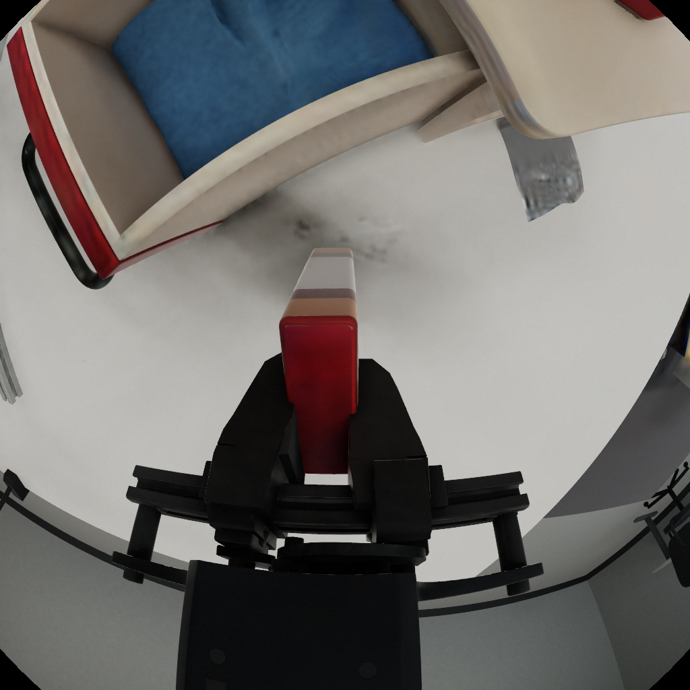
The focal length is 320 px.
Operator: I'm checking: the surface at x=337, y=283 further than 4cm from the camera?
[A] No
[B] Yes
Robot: B
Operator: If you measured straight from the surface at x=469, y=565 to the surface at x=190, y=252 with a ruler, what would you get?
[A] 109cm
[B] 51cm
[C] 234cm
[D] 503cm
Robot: B
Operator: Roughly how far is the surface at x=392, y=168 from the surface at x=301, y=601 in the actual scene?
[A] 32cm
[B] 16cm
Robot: B
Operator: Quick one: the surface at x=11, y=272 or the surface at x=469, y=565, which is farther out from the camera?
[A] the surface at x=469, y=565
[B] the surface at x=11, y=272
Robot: A
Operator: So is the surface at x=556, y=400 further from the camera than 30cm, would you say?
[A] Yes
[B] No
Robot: B
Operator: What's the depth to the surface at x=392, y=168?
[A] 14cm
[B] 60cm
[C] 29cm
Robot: A
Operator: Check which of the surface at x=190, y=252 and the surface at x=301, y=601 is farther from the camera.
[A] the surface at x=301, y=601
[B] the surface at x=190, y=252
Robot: B
